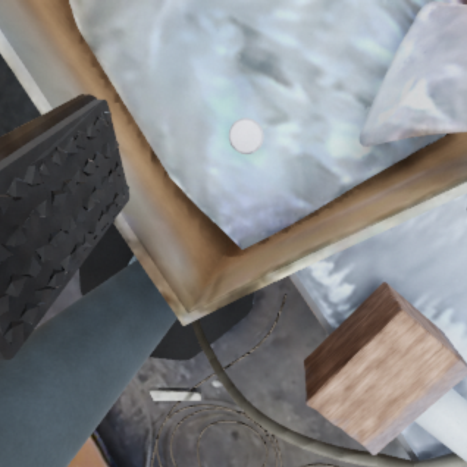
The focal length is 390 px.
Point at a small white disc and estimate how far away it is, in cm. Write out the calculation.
Pixel: (250, 132)
Endpoints: (246, 117), (246, 154)
Size in pixels = 154 - 117 = 37 px
Real size ~ 1.7 cm
Depth = focal length * real size / size in pixels = 390 * 1.7 / 37 = 17.9 cm
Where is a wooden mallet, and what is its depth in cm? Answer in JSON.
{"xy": [404, 350], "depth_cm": 24.2}
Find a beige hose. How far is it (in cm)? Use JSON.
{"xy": [451, 463], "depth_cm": 29.8}
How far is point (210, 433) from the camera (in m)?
1.220
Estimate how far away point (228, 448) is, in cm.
122.9
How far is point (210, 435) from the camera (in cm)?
122.2
